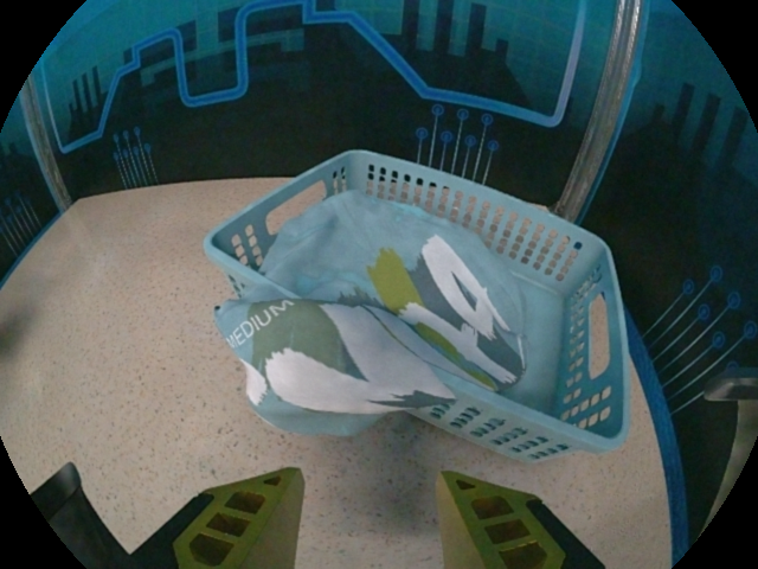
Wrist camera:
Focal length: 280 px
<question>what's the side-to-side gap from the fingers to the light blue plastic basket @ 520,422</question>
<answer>right 6.8 centimeters</answer>
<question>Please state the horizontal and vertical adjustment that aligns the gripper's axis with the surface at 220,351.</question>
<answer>left 12.7 centimeters, then down 1.8 centimeters</answer>
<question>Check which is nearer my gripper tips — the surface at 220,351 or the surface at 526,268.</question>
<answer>the surface at 220,351</answer>
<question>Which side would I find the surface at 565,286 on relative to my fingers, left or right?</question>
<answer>right</answer>
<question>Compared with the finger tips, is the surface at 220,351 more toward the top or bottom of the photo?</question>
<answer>top</answer>
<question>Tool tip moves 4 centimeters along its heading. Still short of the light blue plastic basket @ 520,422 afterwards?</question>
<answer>no</answer>
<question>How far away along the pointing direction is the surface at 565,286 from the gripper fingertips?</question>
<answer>18.4 centimeters</answer>
